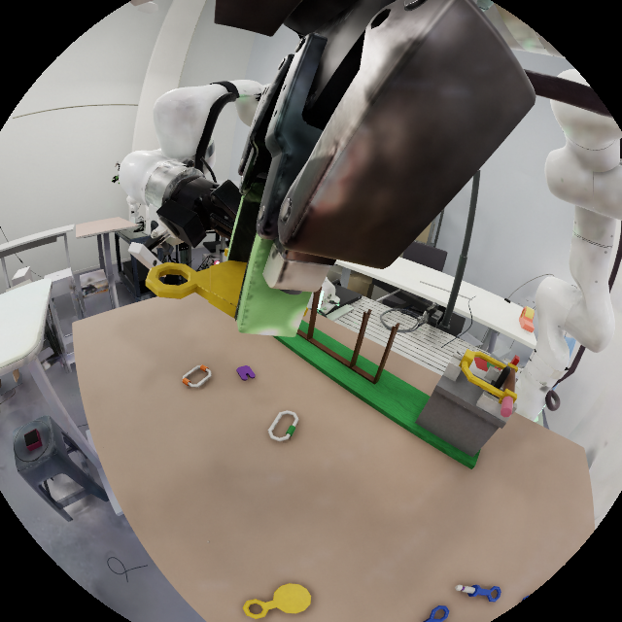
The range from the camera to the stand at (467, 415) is 28.6cm.
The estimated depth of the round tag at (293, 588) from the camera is 13.0cm.
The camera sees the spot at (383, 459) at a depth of 29.9cm.
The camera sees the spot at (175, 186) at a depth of 27.3cm.
